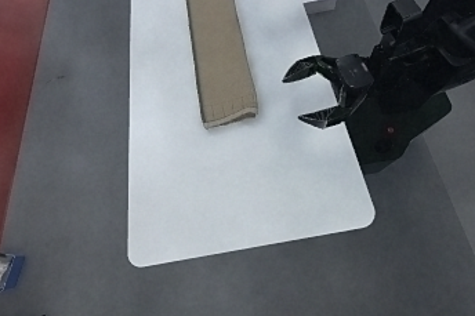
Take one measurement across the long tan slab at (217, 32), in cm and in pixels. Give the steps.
True size ≈ 16.6 cm
Opposite edges: (190, 38), (240, 28)
Apparent size = √((240 - 190)² + (38 - 28)²) = 51 px
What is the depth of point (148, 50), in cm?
73.2
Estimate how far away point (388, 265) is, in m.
1.149
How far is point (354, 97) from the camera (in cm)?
43.6
